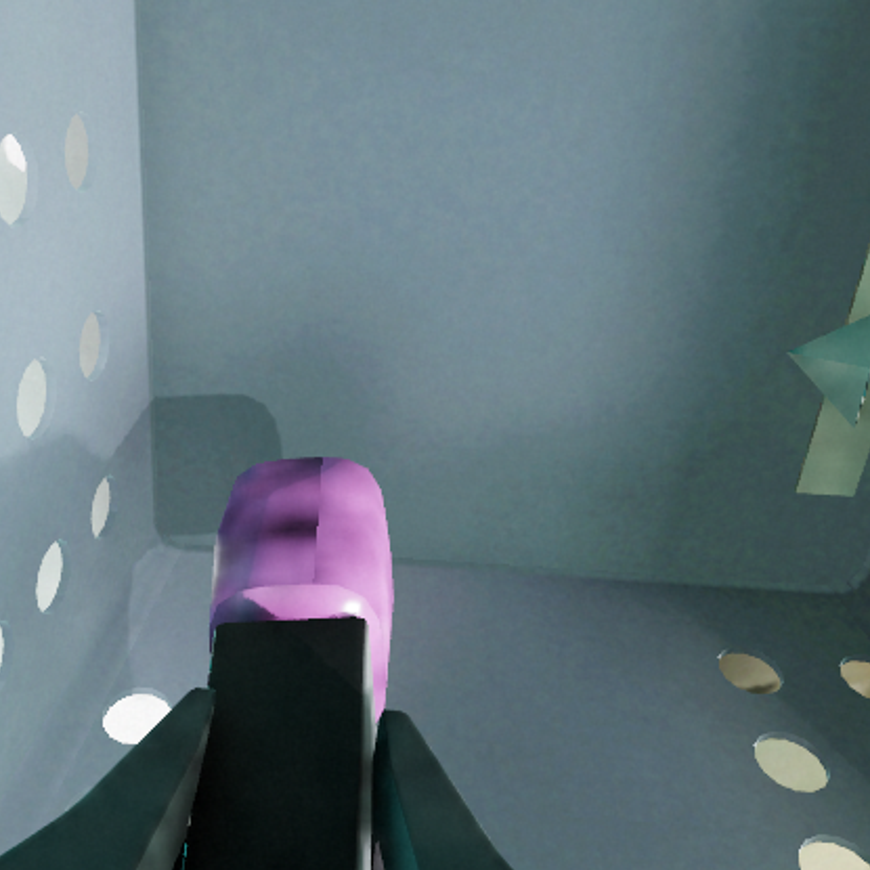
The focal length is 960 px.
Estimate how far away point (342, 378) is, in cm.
18.1
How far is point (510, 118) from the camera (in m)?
0.158
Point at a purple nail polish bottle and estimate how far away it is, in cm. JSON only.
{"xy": [309, 539], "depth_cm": 13.0}
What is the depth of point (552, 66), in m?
0.154
